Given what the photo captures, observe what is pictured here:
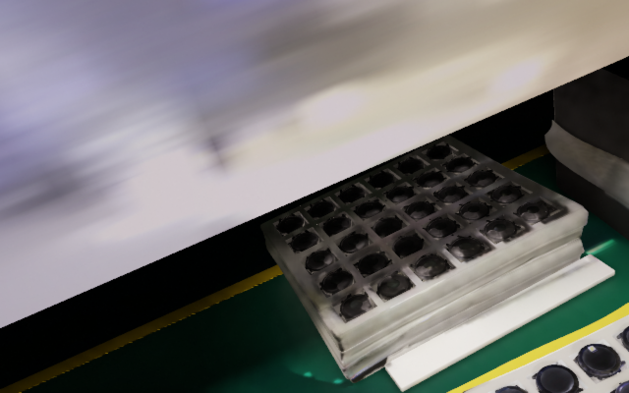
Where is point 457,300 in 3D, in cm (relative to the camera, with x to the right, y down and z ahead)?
(21.8, 15.8, 90.4)

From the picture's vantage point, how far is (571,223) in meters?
0.921

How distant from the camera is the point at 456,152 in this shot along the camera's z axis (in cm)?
113.9

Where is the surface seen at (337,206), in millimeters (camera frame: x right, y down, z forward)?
(43, 19, 1107)

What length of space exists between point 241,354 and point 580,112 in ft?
2.277

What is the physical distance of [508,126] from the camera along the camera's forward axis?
53.91 inches

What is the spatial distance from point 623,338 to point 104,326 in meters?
0.894

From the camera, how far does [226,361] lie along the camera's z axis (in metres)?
0.997

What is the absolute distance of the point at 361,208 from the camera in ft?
3.494

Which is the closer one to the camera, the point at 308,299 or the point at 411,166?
the point at 308,299

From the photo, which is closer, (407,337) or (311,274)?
(407,337)

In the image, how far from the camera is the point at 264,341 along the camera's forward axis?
101.1 centimetres

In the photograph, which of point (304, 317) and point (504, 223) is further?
point (304, 317)

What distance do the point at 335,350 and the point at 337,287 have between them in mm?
97

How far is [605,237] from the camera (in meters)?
1.009

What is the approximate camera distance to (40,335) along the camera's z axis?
1176mm

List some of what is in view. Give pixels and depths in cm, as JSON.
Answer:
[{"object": "white strip", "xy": [546, 290], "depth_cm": 93.3}, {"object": "white tray", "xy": [516, 377], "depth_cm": 77.1}, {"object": "watch case", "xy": [428, 270], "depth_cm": 89.3}]

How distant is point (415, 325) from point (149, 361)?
0.475 meters
